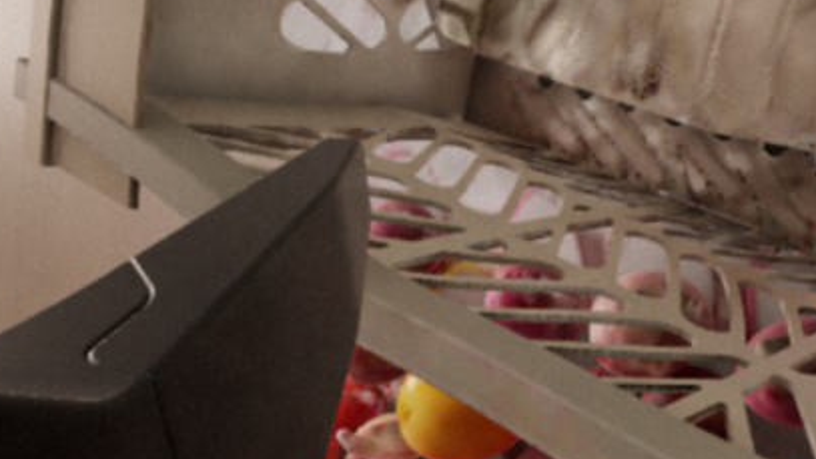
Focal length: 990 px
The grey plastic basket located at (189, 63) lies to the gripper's left.
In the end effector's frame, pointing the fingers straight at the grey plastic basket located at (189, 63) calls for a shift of 11.7 cm left and 7.3 cm down.
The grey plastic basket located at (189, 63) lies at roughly 32.2 cm from the camera.
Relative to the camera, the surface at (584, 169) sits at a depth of 39.2 cm.
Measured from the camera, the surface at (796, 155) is 34.5 cm away.
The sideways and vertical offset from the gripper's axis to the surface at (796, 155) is 8.8 cm right and 11.0 cm down.
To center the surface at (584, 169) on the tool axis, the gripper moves 1.7 cm right and 13.7 cm down.
